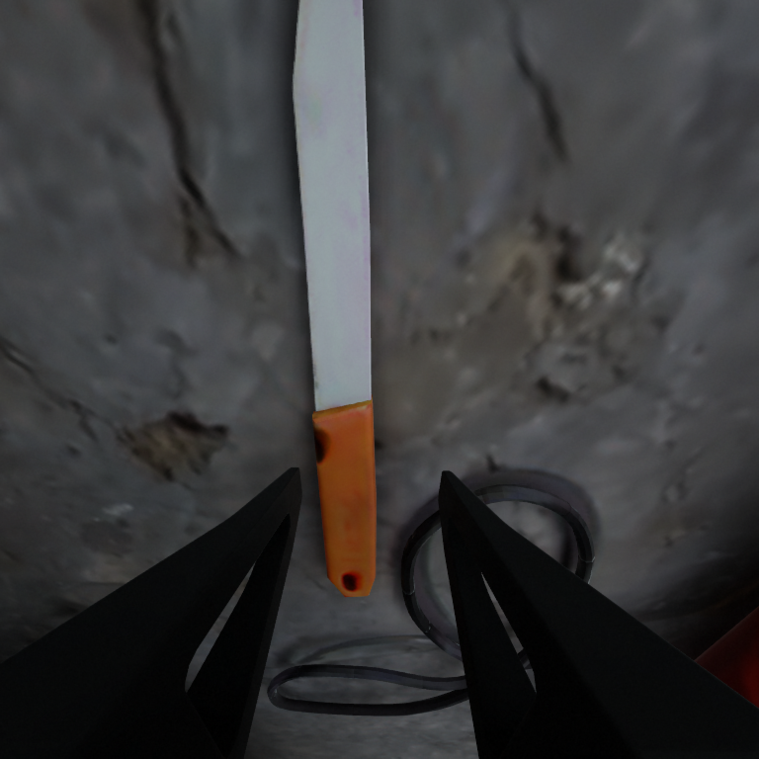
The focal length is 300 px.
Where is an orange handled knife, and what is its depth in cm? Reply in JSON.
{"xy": [333, 65], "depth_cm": 6.3}
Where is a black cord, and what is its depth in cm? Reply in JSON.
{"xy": [451, 699], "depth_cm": 18.1}
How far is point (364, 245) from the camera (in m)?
0.079
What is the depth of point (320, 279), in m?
0.083
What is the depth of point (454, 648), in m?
0.169
